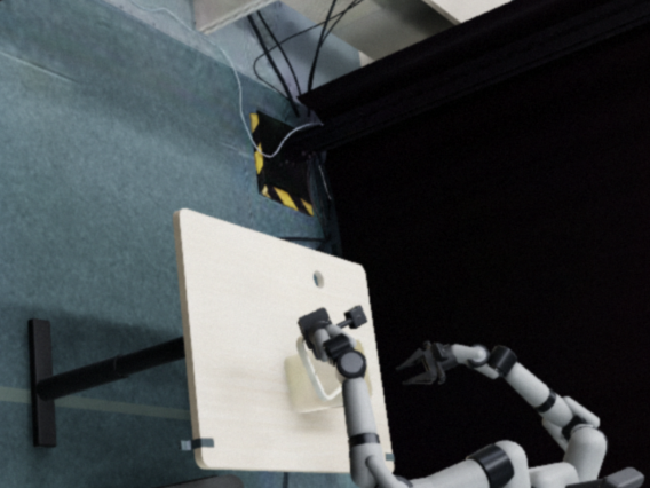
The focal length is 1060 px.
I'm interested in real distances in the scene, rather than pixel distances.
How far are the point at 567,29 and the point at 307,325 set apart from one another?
1.701 meters

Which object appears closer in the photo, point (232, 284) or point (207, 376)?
point (207, 376)

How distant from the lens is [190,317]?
237.6 centimetres

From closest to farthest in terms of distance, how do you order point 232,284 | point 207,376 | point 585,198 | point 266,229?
point 207,376
point 232,284
point 585,198
point 266,229

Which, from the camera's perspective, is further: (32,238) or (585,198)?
(585,198)

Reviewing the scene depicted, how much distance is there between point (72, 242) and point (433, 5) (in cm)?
161.3

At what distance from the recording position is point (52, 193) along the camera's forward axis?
300.4cm

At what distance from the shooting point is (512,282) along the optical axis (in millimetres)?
3616

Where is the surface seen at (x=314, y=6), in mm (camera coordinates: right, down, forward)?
(-39, -855, 3841)

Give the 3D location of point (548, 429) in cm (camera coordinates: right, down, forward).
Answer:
(56.8, 46.9, 270.4)

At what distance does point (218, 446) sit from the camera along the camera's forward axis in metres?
2.328

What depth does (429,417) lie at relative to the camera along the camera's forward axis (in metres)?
3.759

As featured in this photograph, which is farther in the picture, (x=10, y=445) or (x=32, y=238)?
(x=32, y=238)

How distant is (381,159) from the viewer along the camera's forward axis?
4.109 meters

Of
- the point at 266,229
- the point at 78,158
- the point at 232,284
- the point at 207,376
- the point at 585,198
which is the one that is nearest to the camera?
the point at 207,376

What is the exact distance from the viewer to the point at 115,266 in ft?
10.277

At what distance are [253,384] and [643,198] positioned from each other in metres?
1.570

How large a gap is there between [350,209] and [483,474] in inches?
81.62

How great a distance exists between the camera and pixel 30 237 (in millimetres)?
2886

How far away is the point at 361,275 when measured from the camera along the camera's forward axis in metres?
3.068

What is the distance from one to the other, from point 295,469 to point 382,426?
451mm

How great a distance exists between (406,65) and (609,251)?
3.232 feet

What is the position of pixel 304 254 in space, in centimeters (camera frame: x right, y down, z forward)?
(-5.4, 2.9, 284.9)
